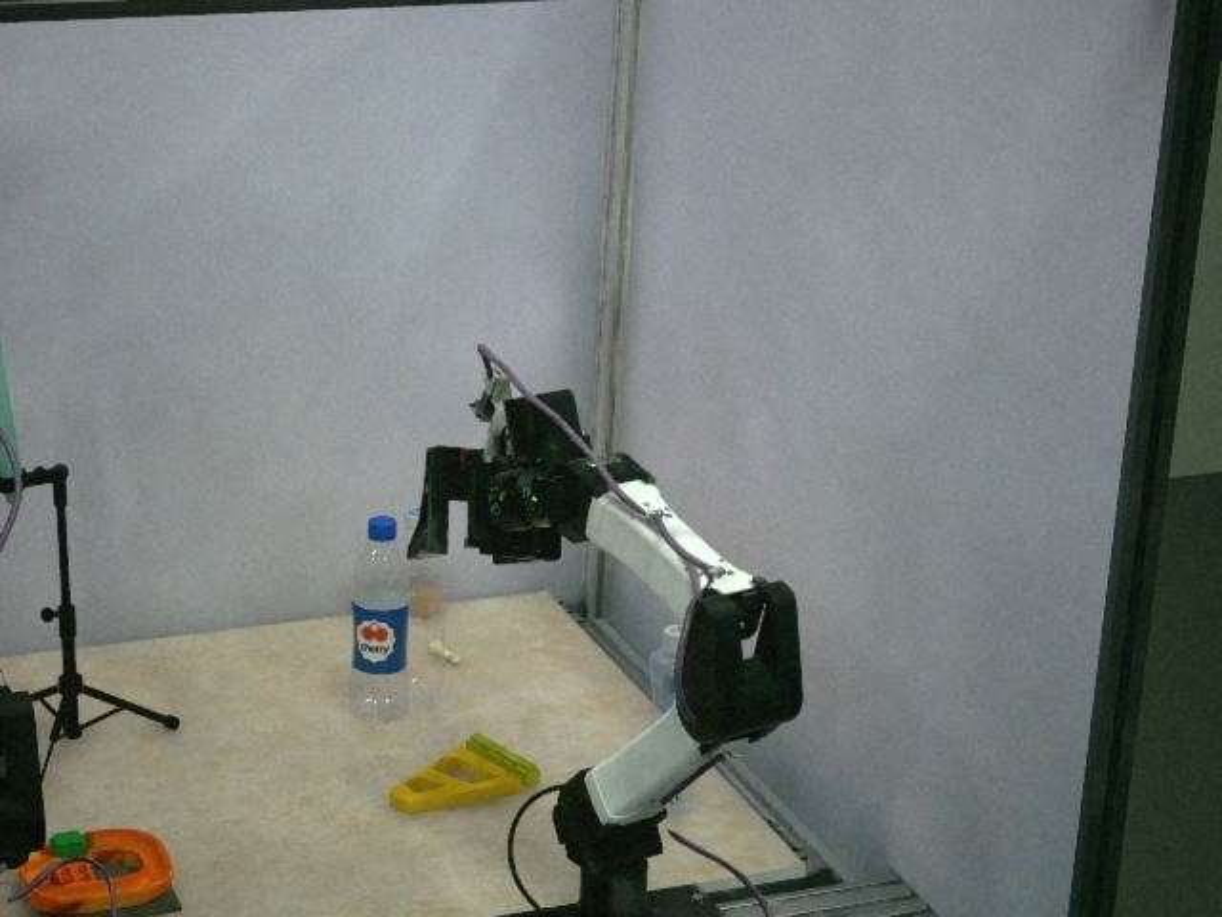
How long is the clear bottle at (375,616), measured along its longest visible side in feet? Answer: 0.7
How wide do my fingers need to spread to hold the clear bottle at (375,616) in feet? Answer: 0.2
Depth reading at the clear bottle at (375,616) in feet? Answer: 10.3
